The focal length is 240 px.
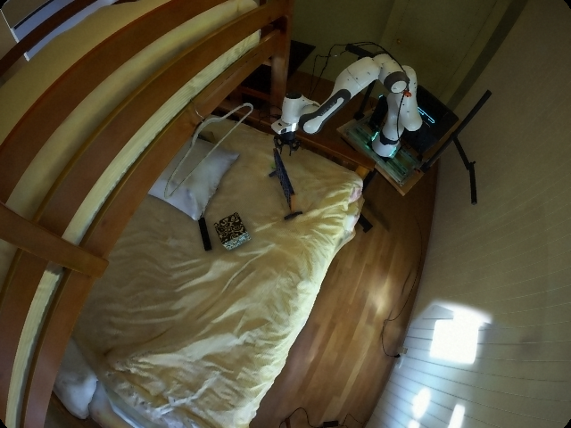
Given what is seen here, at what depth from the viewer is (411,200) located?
88.68 inches

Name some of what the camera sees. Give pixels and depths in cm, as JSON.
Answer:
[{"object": "white clothes hanger", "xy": [202, 124], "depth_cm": 66.0}, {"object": "blue gameboard", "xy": [289, 190], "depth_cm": 101.7}, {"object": "patterned black box", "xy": [237, 233], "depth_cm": 107.1}]

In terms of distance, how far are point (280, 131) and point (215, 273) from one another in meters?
0.72

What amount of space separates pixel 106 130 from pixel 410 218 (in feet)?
7.91

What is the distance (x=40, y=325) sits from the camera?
1.030 feet

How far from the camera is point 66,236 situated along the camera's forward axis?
36.3 centimetres

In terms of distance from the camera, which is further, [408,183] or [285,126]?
[408,183]

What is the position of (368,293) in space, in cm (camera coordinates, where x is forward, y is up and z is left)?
(186.6, -66.6, -68.8)

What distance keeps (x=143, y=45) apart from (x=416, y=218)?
2.46 metres

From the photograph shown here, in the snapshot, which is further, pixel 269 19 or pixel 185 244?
pixel 185 244

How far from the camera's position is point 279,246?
1137 mm

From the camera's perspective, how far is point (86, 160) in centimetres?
33.8

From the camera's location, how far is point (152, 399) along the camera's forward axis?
2.563ft

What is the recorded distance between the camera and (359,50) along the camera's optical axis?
0.98m

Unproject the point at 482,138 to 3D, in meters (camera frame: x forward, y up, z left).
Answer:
(1.610, 0.682, -1.781)

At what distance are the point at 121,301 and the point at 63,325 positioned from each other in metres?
0.67

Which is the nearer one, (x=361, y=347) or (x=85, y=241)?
(x=85, y=241)

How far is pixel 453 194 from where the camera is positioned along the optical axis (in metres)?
1.91
